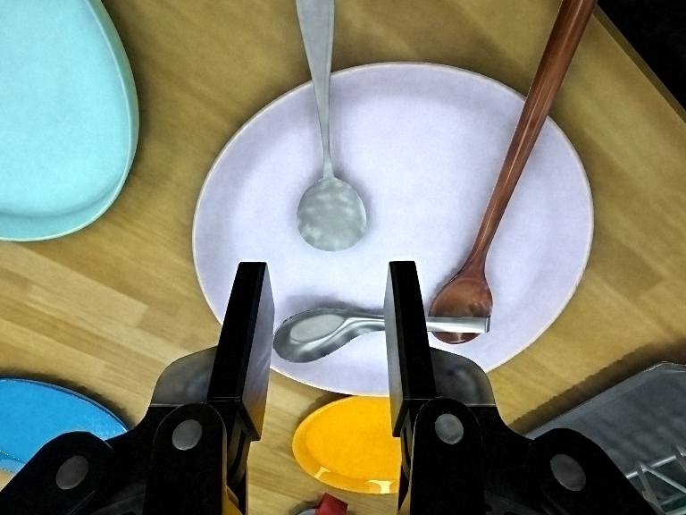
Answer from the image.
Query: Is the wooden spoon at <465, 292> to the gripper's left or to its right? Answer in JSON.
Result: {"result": "right"}
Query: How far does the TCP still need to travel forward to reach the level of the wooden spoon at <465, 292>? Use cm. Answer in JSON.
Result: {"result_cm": 10.4}
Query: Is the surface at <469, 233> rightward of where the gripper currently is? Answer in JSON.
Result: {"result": true}
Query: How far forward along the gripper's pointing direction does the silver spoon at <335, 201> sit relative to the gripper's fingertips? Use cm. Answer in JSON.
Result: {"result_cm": 11.9}
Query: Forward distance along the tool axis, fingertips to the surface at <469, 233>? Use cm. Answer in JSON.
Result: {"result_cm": 11.6}
